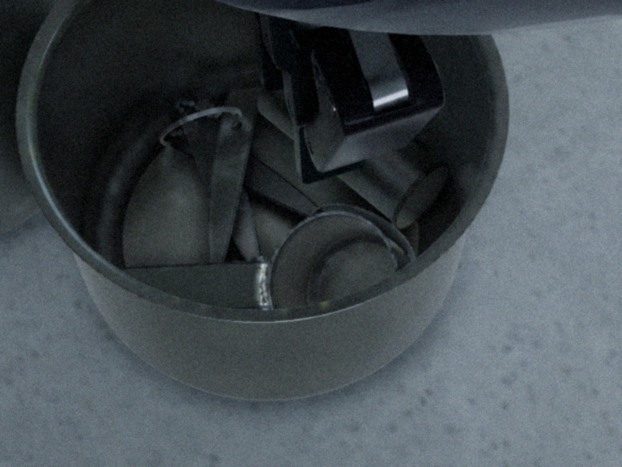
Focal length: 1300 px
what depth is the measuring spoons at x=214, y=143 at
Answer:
55.9 centimeters
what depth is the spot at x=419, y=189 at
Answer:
52.3 centimeters
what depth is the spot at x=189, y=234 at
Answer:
54.3 centimeters
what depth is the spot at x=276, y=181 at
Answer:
54.9 centimeters
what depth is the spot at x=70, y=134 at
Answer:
50.7 centimeters
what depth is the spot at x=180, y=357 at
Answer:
47.2 centimeters
